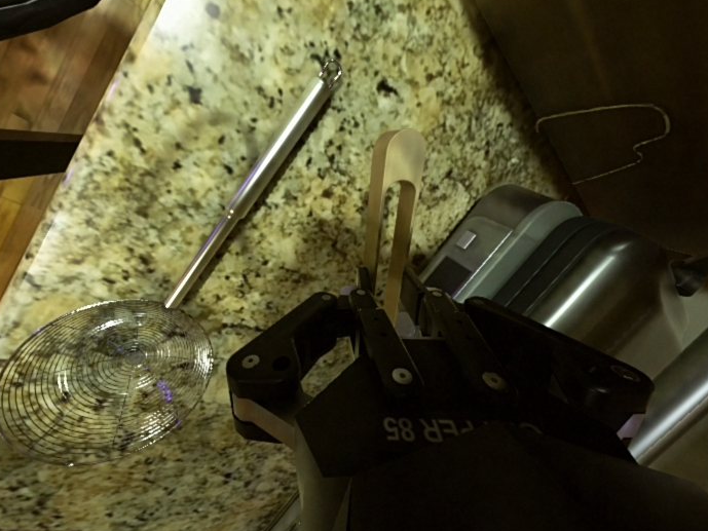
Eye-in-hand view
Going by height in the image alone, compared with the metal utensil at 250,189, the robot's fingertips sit lower.
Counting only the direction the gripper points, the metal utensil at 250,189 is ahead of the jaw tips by 4cm.
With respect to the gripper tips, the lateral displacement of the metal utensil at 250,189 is 11cm left.
